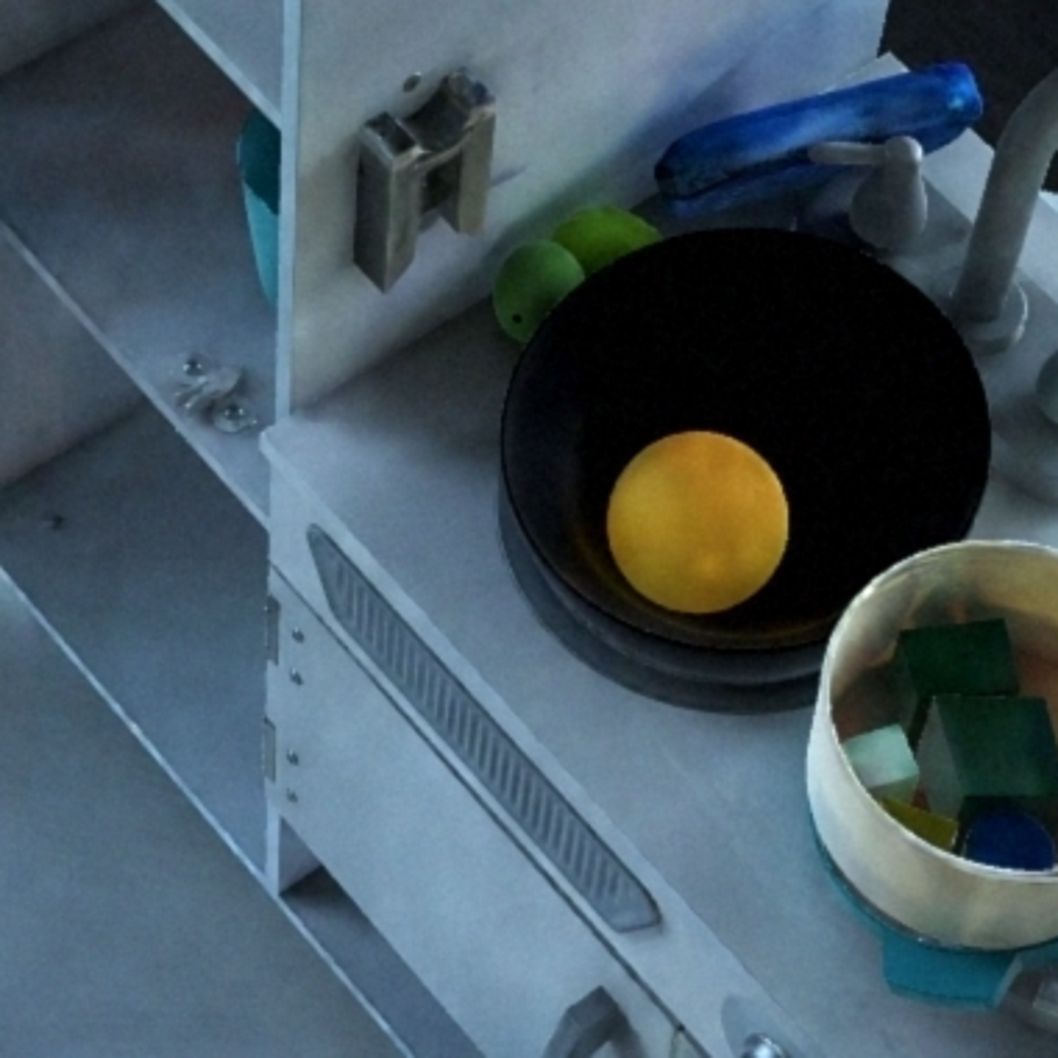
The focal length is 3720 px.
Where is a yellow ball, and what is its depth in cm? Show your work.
Location: (675, 494)
Endpoints: (607, 522), (787, 522)
Apparent size = 787 − 607 = 180 px
Actual size ≈ 6.2 cm
Distance from the camera = focal length × actual size ÷ apparent size = 3720 × 6.2 ÷ 180 = 128.1 cm
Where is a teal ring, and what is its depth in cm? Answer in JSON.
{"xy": [934, 973], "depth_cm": 119.3}
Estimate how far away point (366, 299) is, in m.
1.30
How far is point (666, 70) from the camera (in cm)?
133.4
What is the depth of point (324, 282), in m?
1.27
